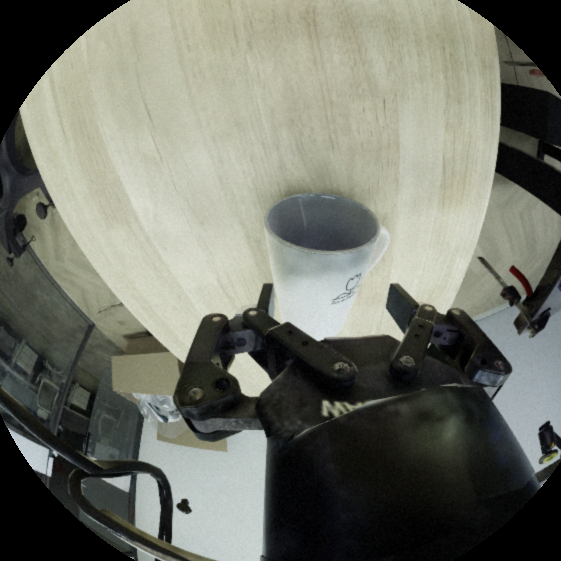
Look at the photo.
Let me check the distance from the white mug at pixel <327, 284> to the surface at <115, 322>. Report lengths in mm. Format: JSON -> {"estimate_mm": 1920}
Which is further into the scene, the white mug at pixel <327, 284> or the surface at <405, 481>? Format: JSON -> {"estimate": "white mug at pixel <327, 284>"}
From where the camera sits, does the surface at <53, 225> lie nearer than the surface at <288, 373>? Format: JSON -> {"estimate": false}
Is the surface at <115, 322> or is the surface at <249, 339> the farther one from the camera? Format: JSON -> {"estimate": "surface at <115, 322>"}
